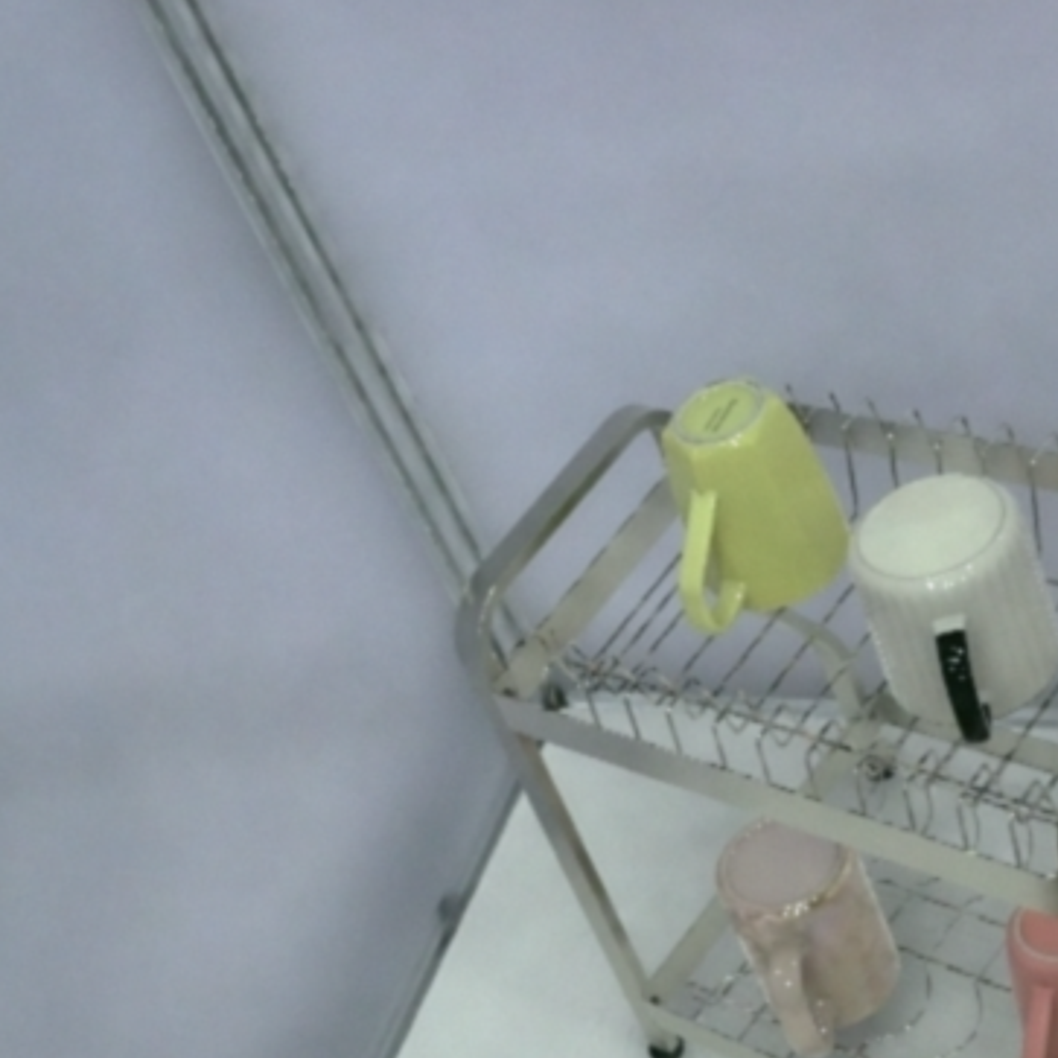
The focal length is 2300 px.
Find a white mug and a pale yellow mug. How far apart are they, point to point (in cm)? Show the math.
White mug: pixel (969, 628), depth ≈ 111.5 cm
Pale yellow mug: pixel (727, 473), depth ≈ 121.9 cm
Offset in the image plane ≈ 13.3 cm
Depth offset = 121.9 - 111.5 = 10.4 cm
Total distance = sqrt(offset in the image plane^2 + depth offset^2) = sqrt(13.3^2 + 10.4^2) = 16.9 cm
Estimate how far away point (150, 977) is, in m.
1.525
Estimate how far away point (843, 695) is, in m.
1.570
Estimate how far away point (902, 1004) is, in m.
1.490
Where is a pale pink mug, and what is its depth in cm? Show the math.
Pixel: (808, 937)
Opposite edges: (746, 958), (874, 897)
Apparent span = sqrt((874 - 746)^2 + (958 - 897)^2) = 142 px
Actual span ≈ 8.6 cm
Depth = focal length * actual span / apparent span = 2300 * 8.6 / 142 = 139.3 cm
